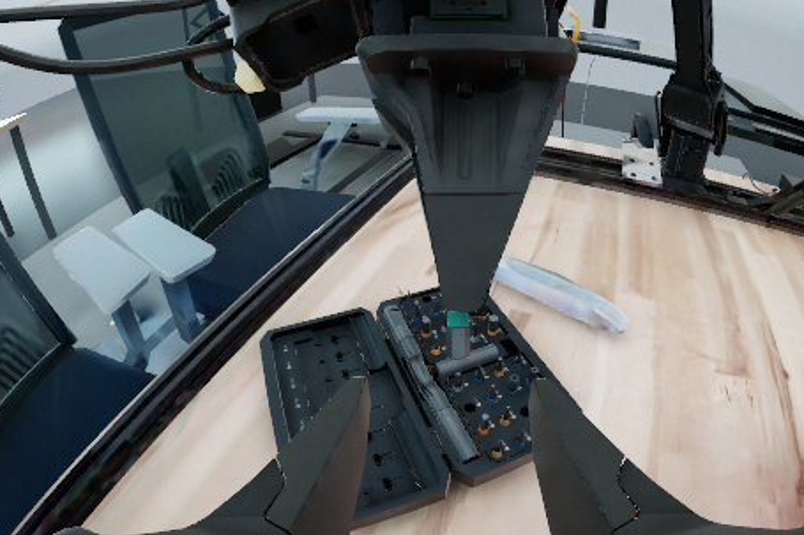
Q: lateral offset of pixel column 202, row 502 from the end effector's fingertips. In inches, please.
Left 5.8 in
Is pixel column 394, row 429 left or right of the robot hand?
Left
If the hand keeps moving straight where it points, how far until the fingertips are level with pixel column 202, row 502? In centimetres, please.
~3.9 cm
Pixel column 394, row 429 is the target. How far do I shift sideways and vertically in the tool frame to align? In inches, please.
Left 1.2 in; down 4.7 in
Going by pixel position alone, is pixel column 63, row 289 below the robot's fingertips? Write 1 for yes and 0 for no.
0
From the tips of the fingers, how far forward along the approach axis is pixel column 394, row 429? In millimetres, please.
~96 mm
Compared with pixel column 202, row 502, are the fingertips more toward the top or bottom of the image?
Top
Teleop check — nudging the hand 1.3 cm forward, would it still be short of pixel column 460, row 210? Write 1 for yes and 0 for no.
1
